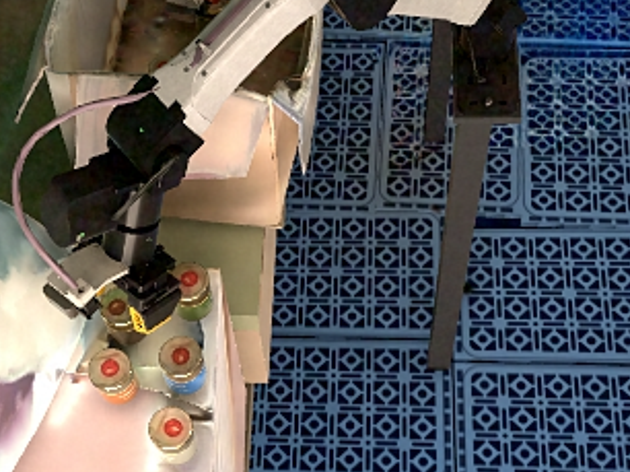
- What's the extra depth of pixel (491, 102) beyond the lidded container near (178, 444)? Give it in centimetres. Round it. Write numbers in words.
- twenty-one centimetres
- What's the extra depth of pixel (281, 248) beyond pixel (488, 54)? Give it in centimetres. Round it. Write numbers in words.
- one hundred centimetres
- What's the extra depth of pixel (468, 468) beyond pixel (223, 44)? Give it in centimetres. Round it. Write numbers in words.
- one hundred eight centimetres
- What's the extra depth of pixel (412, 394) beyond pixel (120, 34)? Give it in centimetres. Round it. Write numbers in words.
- forty-eight centimetres
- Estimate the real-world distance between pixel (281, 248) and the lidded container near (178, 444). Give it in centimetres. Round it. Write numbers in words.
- one hundred twenty-four centimetres
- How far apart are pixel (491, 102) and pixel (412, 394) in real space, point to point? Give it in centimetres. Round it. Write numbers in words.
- ninety-six centimetres
